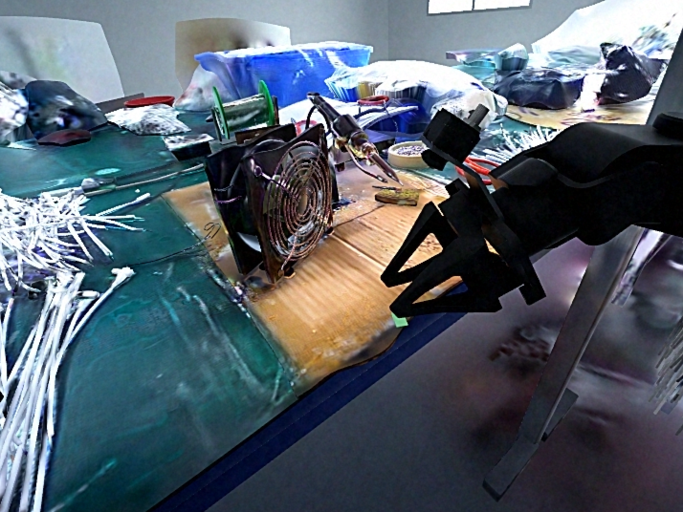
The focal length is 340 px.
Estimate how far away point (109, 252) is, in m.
0.391
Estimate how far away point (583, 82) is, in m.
0.915
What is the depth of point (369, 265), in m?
0.364
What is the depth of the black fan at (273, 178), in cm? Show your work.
True size: about 13.2 cm
Edges: (258, 134), (302, 258)
Apparent size = sqrt((302 - 258)^2 + (258 - 134)^2) = 132 px
Distance from the camera = focal length * true size / apparent size = 340 * 13.2 / 132 = 34.0 cm
